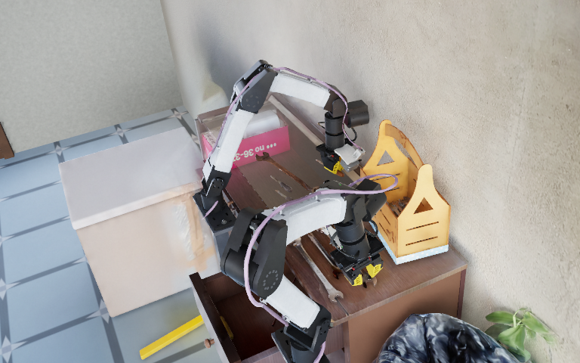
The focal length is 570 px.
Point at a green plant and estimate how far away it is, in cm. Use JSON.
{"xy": [504, 332], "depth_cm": 133.4}
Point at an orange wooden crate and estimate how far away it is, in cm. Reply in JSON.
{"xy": [398, 237], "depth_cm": 138.5}
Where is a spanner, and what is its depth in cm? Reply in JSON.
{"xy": [295, 242], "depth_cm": 152.3}
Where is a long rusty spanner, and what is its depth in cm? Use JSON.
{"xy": [265, 156], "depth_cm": 189.2}
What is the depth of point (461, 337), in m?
1.319
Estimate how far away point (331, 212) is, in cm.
104.1
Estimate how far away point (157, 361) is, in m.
2.543
